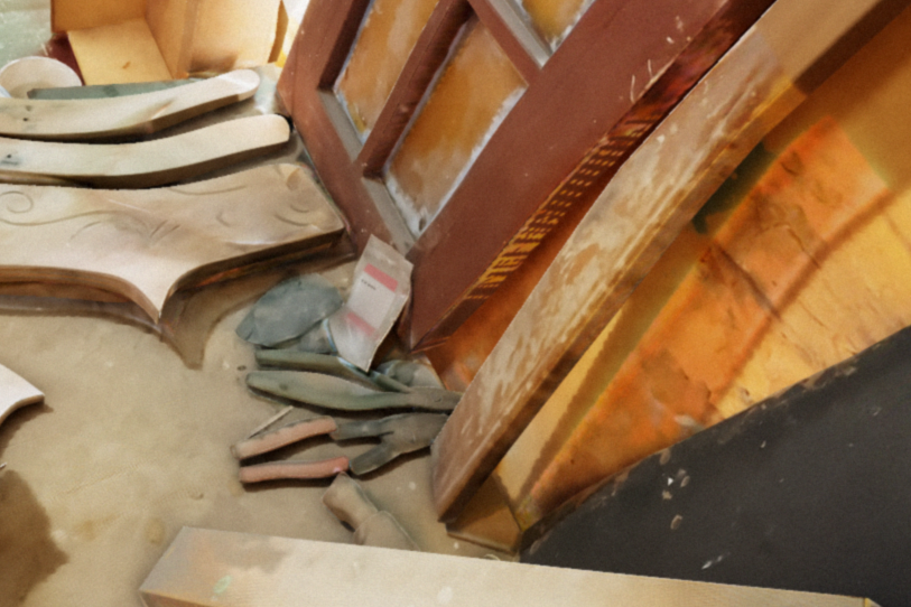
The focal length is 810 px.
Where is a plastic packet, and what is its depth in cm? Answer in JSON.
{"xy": [366, 325], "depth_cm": 78.1}
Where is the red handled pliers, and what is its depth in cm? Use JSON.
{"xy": [394, 428], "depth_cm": 74.5}
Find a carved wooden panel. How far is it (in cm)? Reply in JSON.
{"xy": [154, 237], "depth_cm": 76.1}
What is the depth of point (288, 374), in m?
0.75
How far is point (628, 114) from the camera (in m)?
0.52
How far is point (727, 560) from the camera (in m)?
0.44
